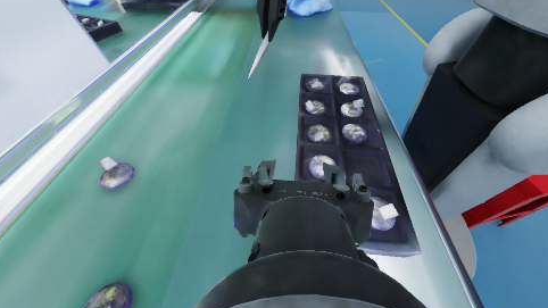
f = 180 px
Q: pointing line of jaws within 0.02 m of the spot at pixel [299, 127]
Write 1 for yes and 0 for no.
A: 0
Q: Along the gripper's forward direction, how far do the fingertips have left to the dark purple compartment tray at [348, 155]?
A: 0.064 m
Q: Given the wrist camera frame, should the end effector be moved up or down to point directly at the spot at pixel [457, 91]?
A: up
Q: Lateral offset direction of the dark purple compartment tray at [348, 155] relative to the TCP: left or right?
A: right
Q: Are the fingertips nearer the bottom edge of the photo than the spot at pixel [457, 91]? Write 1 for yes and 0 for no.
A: 1
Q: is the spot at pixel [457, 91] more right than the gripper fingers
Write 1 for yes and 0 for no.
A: 1
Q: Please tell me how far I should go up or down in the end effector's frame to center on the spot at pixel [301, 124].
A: up: 0.043 m
